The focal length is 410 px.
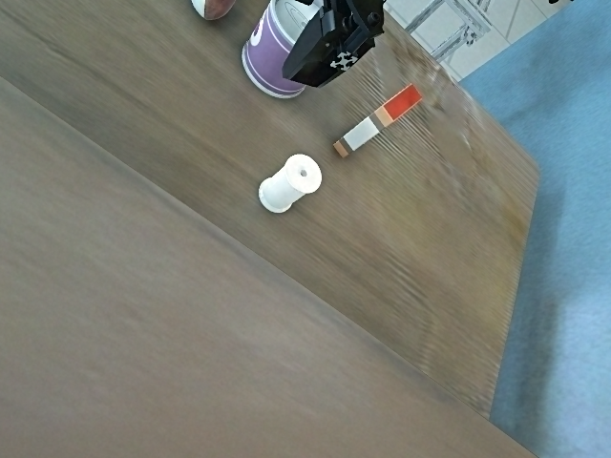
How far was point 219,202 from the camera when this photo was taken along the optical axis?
307 mm

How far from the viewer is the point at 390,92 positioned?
43.4 centimetres

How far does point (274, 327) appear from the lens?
6.54 inches

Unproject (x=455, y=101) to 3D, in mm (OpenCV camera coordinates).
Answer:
(178, -150, 486)

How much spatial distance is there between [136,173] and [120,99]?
0.167m

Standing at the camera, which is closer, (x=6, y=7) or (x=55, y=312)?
(x=55, y=312)

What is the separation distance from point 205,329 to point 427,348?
0.880 feet

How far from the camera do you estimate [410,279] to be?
1.245 feet

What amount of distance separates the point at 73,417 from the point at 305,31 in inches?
7.42

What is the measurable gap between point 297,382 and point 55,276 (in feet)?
0.314

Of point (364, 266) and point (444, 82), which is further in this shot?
point (444, 82)

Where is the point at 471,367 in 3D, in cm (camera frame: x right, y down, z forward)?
(15.6, 13.1, 38.7)

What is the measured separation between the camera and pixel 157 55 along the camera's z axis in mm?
314

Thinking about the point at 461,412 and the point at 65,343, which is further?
the point at 461,412

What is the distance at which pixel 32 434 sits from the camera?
0.397ft

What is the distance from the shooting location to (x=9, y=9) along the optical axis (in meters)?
0.271

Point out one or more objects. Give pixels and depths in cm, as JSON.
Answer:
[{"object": "white spool", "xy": [289, 189], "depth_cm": 29.3}]

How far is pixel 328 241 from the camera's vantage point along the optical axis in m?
0.346
